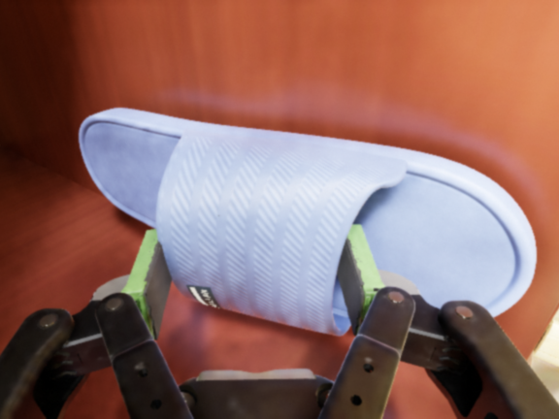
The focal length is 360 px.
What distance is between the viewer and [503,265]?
0.437 feet

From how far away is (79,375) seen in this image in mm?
108

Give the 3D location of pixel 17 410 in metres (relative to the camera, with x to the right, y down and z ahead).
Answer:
(-0.064, 0.049, 0.083)

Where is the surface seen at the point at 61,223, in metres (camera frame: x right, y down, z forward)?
(-0.191, 0.012, 0.300)

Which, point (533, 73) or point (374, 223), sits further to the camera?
point (374, 223)

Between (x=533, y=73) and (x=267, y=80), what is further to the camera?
(x=267, y=80)

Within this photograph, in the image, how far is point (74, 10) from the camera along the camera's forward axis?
232 millimetres

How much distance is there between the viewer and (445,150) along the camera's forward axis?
5.65 inches

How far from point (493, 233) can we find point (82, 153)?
0.247 metres

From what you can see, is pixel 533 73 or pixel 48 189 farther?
pixel 48 189

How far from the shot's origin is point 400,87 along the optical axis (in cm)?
14.2

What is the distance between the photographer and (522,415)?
85mm

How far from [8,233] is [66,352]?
252 mm

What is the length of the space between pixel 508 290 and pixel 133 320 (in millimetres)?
129

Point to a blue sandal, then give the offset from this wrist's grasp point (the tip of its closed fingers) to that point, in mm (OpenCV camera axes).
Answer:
[251, 215], offset (2, -8, -32)

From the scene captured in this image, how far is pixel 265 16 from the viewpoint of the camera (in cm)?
15.9

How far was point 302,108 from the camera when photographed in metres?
0.170
